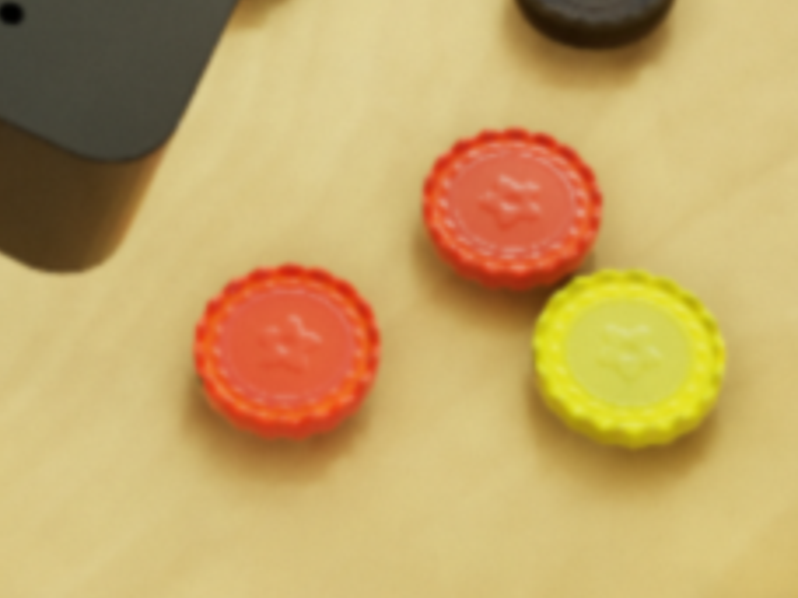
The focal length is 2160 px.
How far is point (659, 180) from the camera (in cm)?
39.2
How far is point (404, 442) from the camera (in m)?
0.361
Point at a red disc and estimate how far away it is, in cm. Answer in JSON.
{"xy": [491, 201], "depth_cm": 38.5}
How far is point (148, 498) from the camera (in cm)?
35.8
